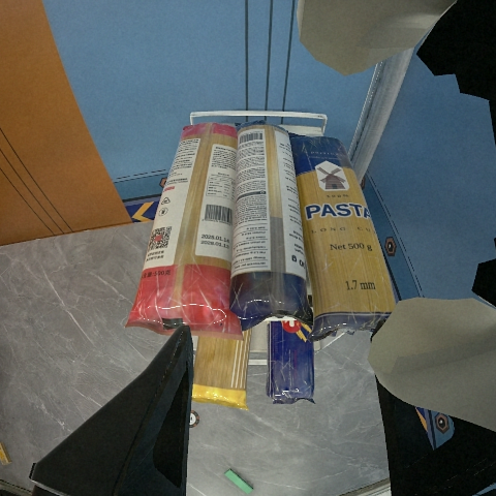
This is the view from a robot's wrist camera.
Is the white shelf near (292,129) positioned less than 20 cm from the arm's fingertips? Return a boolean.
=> False
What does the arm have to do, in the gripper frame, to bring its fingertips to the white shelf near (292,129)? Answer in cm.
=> Right by 5.3 cm, then up by 3.9 cm, then forward by 34.5 cm
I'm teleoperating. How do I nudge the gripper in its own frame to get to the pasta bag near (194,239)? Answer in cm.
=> Left by 5.9 cm, then down by 2.4 cm, then forward by 12.1 cm
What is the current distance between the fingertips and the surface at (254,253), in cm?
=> About 10.7 cm
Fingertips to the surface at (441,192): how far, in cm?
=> About 41.9 cm
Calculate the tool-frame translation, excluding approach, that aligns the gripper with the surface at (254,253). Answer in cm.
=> Left by 1.1 cm, then down by 2.6 cm
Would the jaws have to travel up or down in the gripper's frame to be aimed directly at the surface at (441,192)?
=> Down
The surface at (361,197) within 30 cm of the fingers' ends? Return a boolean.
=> True
